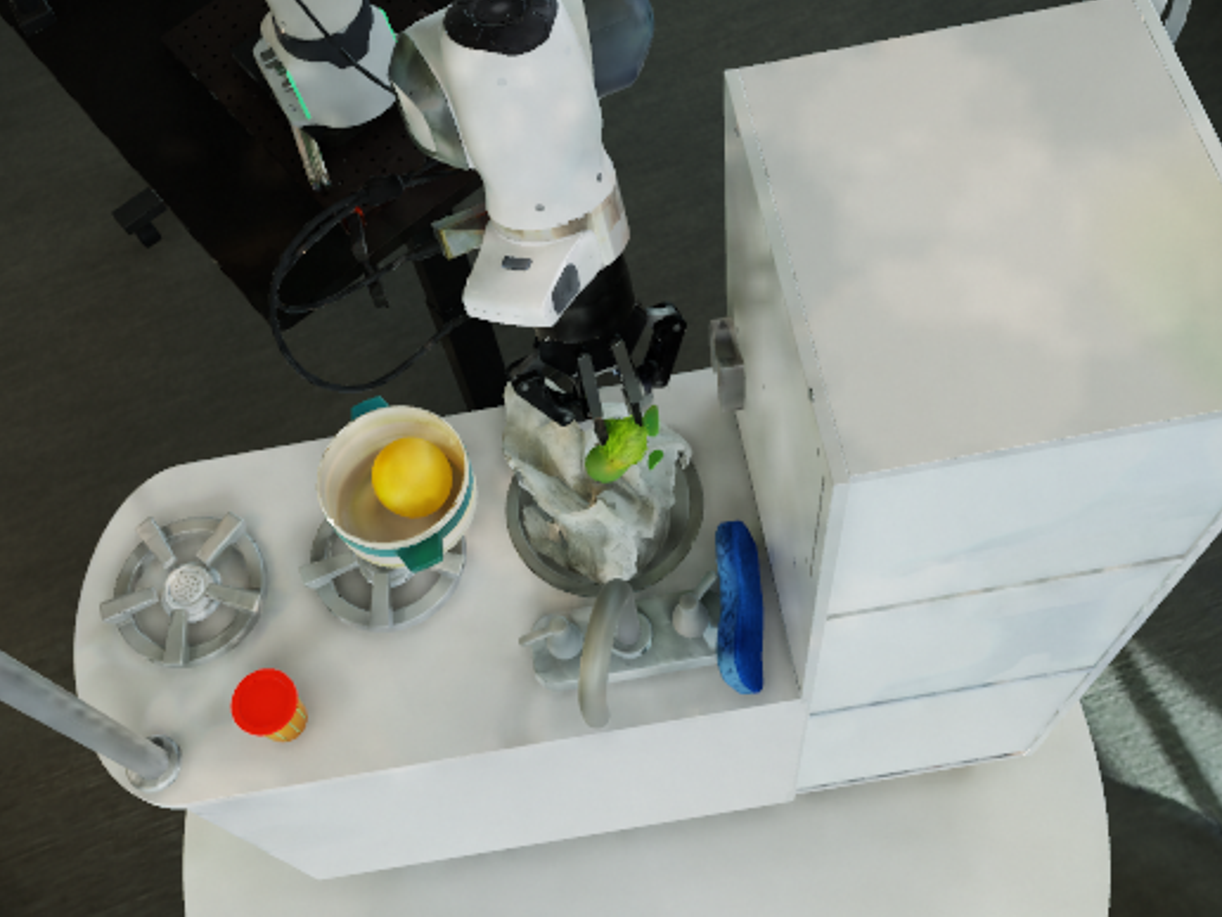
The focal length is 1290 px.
The true width of the orange yellow ball at pixel <408, 477> is 2.5 inches.
The blue sponge is at a depth of 38.3 inches.
The green plush toy at pixel <616, 449> is at a depth of 38.4 inches.
The orange yellow ball at pixel <408, 477> lies at roughly 40.0 inches from the camera.
